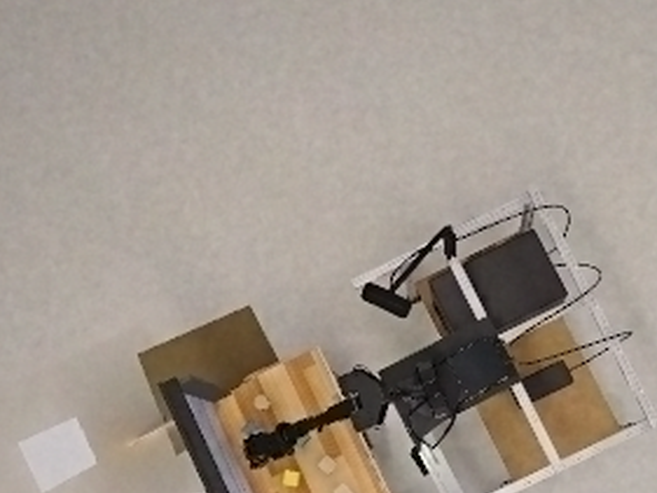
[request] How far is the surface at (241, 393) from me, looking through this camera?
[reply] 2.39 metres
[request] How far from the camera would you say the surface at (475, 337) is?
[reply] 2.33 metres
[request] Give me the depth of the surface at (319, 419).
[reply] 2.03 metres
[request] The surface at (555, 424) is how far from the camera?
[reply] 2.67 metres
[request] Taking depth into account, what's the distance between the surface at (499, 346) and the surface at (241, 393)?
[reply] 0.54 metres
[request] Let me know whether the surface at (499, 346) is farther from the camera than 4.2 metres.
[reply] no
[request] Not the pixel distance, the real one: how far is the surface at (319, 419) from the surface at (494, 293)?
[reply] 0.59 metres
